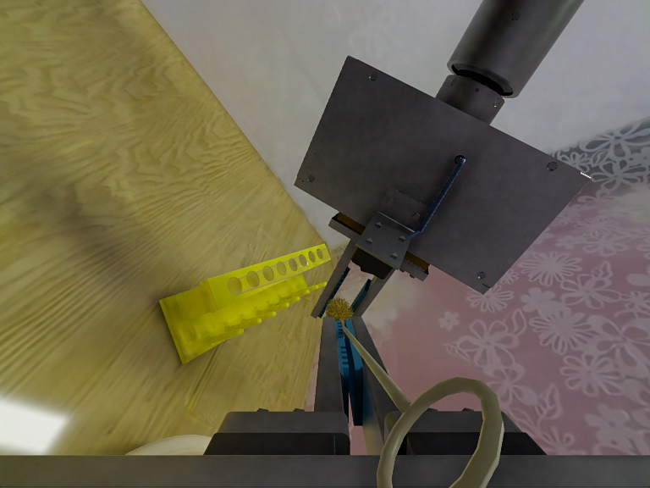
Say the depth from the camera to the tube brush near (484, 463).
Measured from the camera, the tube brush near (484, 463) is 0.7in away.
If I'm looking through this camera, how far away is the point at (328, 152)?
The range from the camera to the point at (328, 152) is 6.9in.
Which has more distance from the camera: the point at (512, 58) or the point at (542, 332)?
Given the point at (542, 332) and the point at (512, 58), the farther one from the lens is the point at (542, 332).
